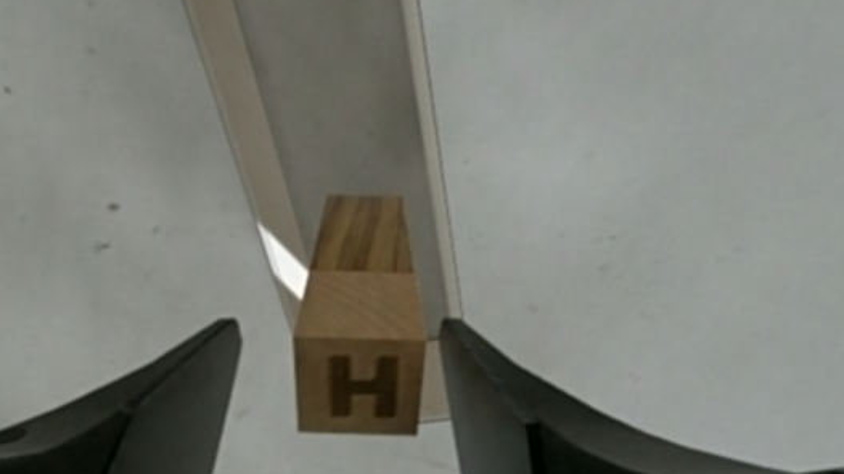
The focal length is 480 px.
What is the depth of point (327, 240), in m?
0.15
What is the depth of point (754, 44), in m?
0.21
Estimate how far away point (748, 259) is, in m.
0.26
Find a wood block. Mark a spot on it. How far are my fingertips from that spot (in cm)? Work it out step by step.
Where the fingertips would meet: pixel (337, 313), depth ≈ 13.8 cm
Wood block: pixel (375, 222), depth ≈ 16.1 cm
Ahead = object depth - fingertip depth = 16.1 - 13.8 = 2.3 cm
Right of the fingertips ≈ 1.1 cm
Down from the fingertips ≈ -2.6 cm
Distance = √(ahead² + right² + down²) = √(2.3² + 1.1² + (-2.6)²) = 3.6 cm
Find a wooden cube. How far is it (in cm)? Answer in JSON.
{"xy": [370, 355], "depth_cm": 10.7}
